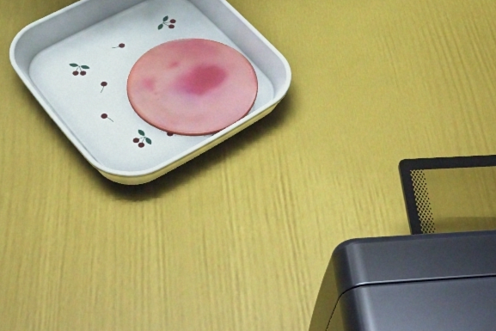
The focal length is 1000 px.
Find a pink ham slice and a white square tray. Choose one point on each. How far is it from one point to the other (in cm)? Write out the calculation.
Pink ham slice: at (200, 105), depth ≈ 63.5 cm
White square tray: at (82, 76), depth ≈ 65.0 cm
Gap in the image plane ≈ 8.0 cm
Depth gap = 65.0 − 63.5 = 1.5 cm
Distance = √(gap in the image plane² + depth gap²) = √(8.0² + 1.5²) = 8.1 cm
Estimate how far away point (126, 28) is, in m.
0.681
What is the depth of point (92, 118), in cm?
62.7
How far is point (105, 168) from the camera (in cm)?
57.9
